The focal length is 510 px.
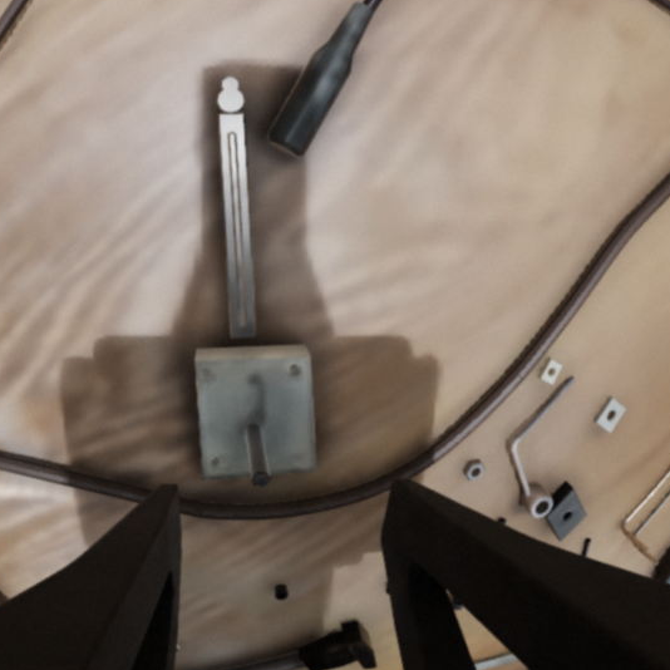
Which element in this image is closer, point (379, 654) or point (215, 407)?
point (215, 407)

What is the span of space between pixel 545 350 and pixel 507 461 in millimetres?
40

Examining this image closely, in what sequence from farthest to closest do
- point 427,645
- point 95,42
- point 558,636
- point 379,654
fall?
point 379,654 > point 95,42 > point 427,645 > point 558,636

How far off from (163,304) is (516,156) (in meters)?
0.104

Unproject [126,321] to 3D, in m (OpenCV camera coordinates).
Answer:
(-0.053, -0.004, 0.122)

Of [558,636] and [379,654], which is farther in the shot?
[379,654]

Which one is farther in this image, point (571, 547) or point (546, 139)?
point (571, 547)

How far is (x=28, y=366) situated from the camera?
0.390 feet

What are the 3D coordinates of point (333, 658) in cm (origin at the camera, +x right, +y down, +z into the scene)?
(0.5, 12.0, 16.3)

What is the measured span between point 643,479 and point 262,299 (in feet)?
0.567

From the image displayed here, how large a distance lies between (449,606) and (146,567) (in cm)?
4.9

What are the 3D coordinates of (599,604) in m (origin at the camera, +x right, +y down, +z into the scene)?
(0.025, 0.023, 0.037)

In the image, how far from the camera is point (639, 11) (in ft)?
0.414

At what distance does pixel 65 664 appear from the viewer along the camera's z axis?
1.02 inches

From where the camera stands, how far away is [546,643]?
0.040 metres

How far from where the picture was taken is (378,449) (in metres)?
0.148

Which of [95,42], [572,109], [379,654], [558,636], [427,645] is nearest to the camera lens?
[558,636]

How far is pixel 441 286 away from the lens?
0.137 m

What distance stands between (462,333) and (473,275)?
0.054 feet

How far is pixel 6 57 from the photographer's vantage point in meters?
0.095

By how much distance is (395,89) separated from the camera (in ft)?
0.391

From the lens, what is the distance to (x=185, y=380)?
0.424 ft
